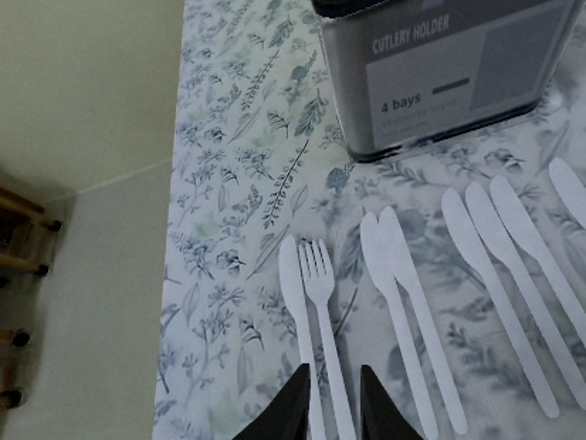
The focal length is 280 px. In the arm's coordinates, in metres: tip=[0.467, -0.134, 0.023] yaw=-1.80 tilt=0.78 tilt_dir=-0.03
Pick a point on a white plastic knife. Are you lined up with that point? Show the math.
White plastic knife: pixel (481, 205)
Where the gripper would land if lowered vertically: (367, 373)
Offset right in the picture ~ 0.095 m
Offset up in the picture ~ 0.129 m
Picture right, in the arm's axes = (cos(yaw), sin(yaw)) = (cos(-1.80), sin(-1.80)) = (-0.227, -0.974)
Picture up, in the arm's axes = (-sin(yaw), cos(yaw)) = (0.974, -0.227)
Move = offset right * picture right + offset up * picture up = 0.095 * (-0.227, -0.974) + 0.129 * (0.974, -0.227) = (0.104, -0.122) m
New position = tip + move = (0.467, -0.134) + (0.104, -0.122) = (0.571, -0.256) m
Distance to move = sqrt(0.104**2 + (-0.122)**2) = 0.160 m
Lined up (within 0.02 m)? 0.160 >= 0.02, so no
